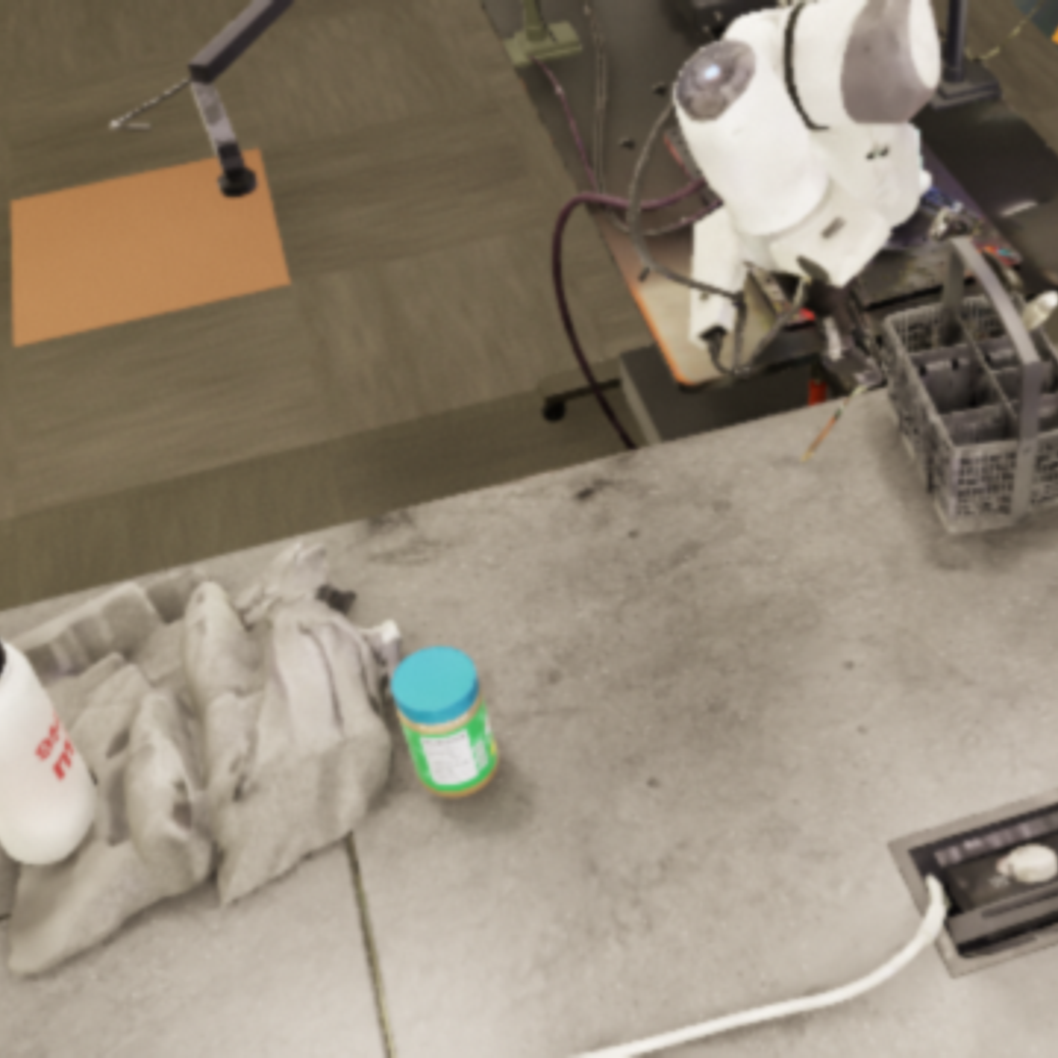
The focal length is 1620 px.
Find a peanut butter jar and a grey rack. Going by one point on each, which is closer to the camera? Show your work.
Peanut butter jar: pixel (448, 756), depth: about 139.6 cm
Grey rack: pixel (1012, 401), depth: about 167.3 cm
Compare the depths: 139.6 < 167.3
Closer: peanut butter jar
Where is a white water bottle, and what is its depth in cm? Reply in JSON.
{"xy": [27, 745], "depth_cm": 132.7}
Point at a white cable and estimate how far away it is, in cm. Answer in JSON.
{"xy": [933, 930], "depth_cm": 128.4}
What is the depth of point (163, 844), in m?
1.348
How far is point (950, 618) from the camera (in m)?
1.558
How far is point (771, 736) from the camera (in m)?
1.471
